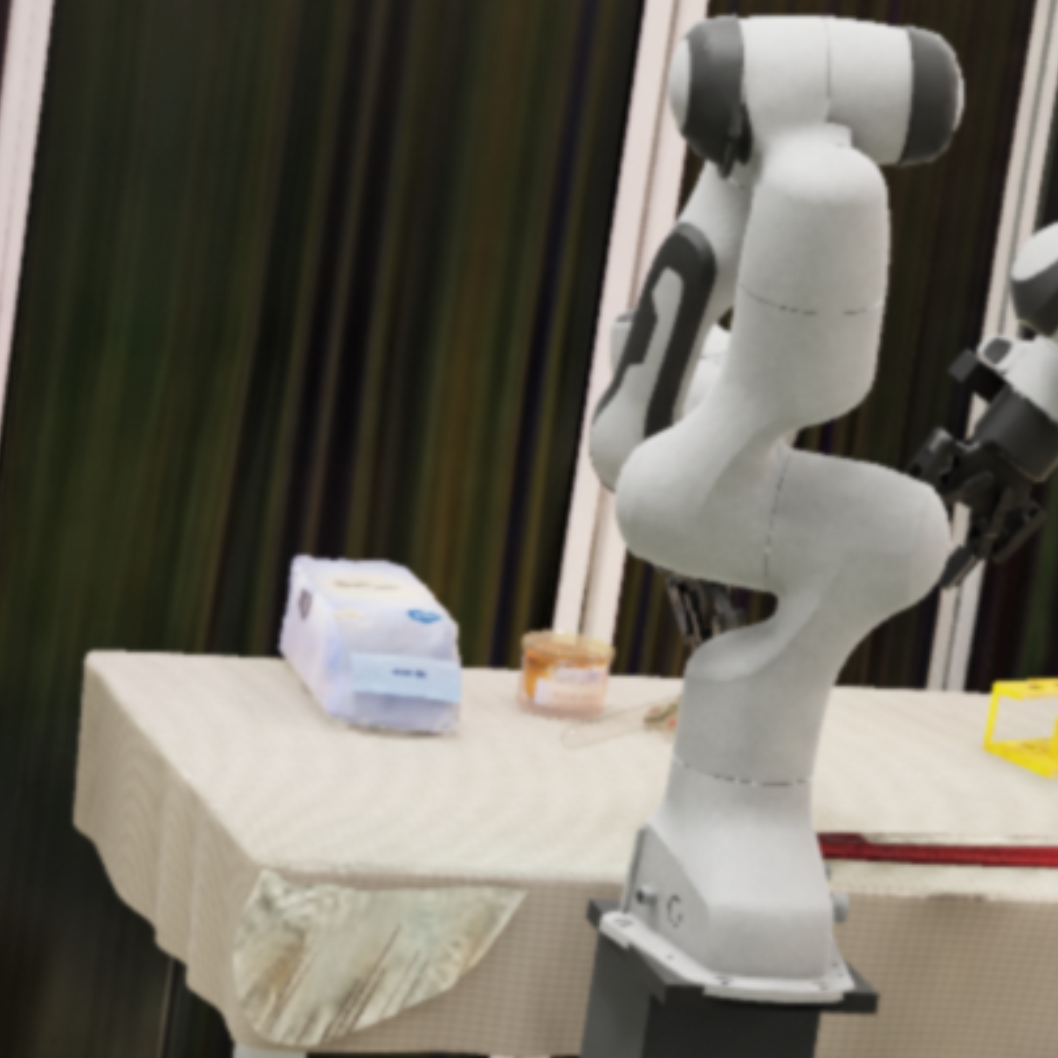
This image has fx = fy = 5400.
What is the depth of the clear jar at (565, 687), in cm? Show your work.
Physical size ~ 7.8 cm
Opposite edges: (518, 682), (606, 693)
Size in pixels = sqrt((606 - 518)**2 + (693 - 682)**2) = 89 px
Distance from the camera = focal length * physical size / size in pixels = 5400 * 7.8 / 89 = 473.3 cm
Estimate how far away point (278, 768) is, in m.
4.491
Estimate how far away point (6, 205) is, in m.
4.858
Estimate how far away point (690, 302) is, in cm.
418.2
